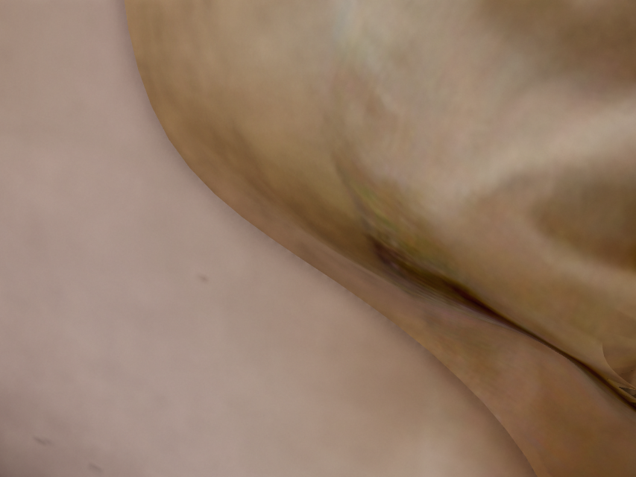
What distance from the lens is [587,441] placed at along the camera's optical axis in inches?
7.27

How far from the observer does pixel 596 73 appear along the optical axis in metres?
0.107

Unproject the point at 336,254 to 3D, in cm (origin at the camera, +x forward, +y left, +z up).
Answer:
(17.5, -0.4, -0.4)

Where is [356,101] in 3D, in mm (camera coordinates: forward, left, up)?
(126, -6, 22)

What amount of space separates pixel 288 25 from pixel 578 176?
5.7 centimetres

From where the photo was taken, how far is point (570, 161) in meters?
0.111

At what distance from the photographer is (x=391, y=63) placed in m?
0.121

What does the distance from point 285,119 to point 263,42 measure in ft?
0.047

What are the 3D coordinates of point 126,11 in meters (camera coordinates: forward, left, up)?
(0.193, 0.047, 0.056)

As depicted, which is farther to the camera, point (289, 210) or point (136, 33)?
point (136, 33)

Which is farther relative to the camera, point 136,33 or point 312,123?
point 136,33

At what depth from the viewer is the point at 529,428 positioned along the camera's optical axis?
0.642 ft

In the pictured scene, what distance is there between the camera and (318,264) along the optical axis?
0.651 feet

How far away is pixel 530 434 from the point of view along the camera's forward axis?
19.6cm

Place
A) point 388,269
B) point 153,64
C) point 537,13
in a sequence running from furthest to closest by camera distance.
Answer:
point 153,64 > point 388,269 > point 537,13

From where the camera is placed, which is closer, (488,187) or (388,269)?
(488,187)

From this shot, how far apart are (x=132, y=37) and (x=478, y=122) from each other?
112 mm

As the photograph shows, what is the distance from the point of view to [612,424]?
0.173 meters

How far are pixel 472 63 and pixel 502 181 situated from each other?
0.018 meters

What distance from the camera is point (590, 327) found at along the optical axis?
0.121 m

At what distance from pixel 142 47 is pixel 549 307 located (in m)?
0.119

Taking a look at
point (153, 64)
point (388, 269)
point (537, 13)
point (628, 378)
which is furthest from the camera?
point (153, 64)

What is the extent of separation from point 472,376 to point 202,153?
8.7 cm
